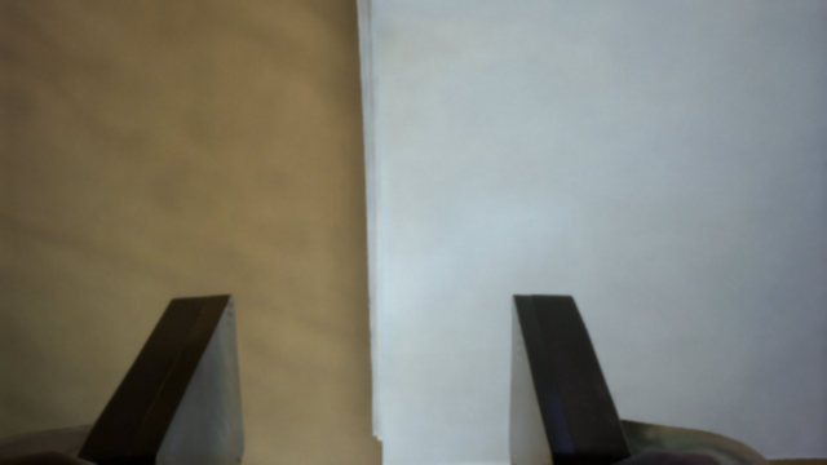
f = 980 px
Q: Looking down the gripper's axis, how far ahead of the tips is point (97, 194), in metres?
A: About 0.097 metres.
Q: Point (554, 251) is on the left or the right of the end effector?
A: Right.
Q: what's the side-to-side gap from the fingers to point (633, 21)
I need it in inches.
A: Right 1.7 inches.
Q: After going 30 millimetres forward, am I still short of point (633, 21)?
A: Yes.
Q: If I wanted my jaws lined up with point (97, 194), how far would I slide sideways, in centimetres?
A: Left 6.4 centimetres.
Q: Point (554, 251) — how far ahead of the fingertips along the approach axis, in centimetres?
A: About 7.7 centimetres.
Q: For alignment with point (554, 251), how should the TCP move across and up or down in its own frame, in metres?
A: Right 0.032 metres, down 0.013 metres.
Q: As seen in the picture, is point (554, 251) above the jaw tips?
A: Yes.
